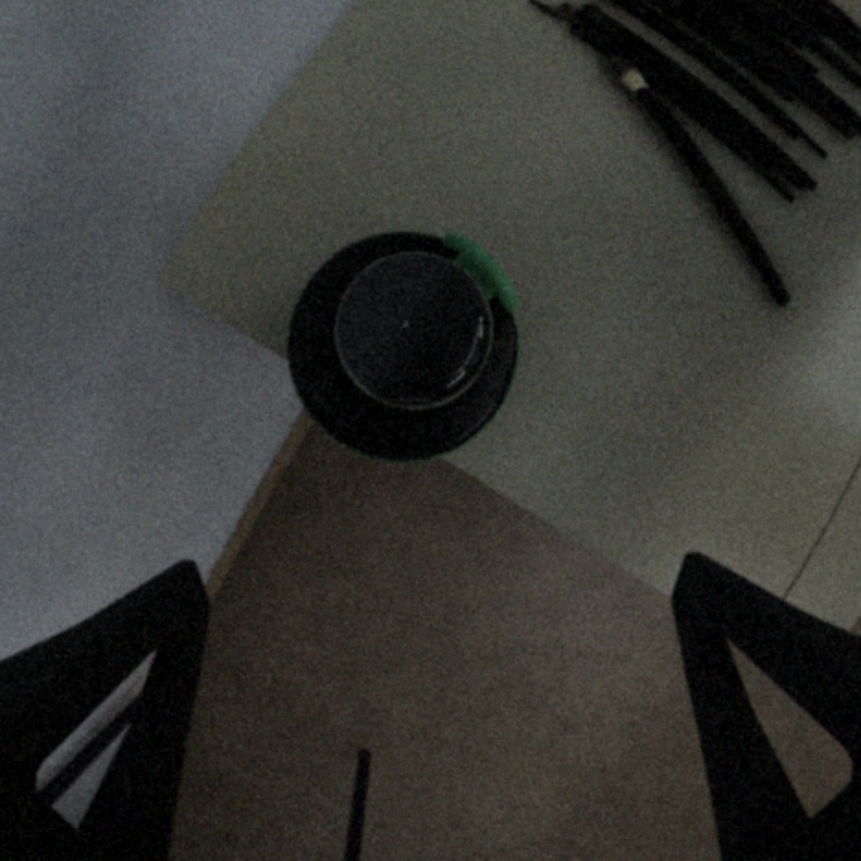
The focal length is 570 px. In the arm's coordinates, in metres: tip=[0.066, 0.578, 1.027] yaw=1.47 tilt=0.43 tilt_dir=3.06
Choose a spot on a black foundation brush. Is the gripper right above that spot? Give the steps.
Black foundation brush: at (731, 210)
Where the gripper would land: (437, 406)
Offset right in the image: about 0.171 m
Offset up in the image: about 0.141 m
Image right, in the arm's axes = (cos(yaw), sin(yaw)) = (cos(1.47), sin(1.47)) = (0.101, 0.995)
Image up, in the arm's axes = (-sin(yaw), cos(yaw)) = (-0.995, 0.101)
Move = offset right * image right + offset up * image up = 0.171 * (0.101, 0.995) + 0.141 * (-0.995, 0.101) = (-0.123, 0.184) m
Target = tip + move = (0.066, 0.578) + (-0.123, 0.184) = (-0.057, 0.762) m
Length of the move = sqrt((-0.123)^2 + 0.184^2) = 0.221 m
Lined up (within 0.02 m)? 0.221 >= 0.02, so no
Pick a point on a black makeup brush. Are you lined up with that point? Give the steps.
Black makeup brush: at (850, 118)
Where the gripper would land: (437, 406)
Offset right in the image: about 0.289 m
Offset up in the image: about 0.226 m
Image right, in the arm's axes = (cos(yaw), sin(yaw)) = (cos(1.47), sin(1.47)) = (0.101, 0.995)
Image up, in the arm's axes = (-sin(yaw), cos(yaw)) = (-0.995, 0.101)
Move = offset right * image right + offset up * image up = 0.289 * (0.101, 0.995) + 0.226 * (-0.995, 0.101) = (-0.196, 0.310) m
Target = tip + move = (0.066, 0.578) + (-0.196, 0.310) = (-0.130, 0.888) m
Length of the move = sqrt((-0.196)^2 + 0.310^2) = 0.367 m
Lined up (within 0.02 m)? 0.367 >= 0.02, so no
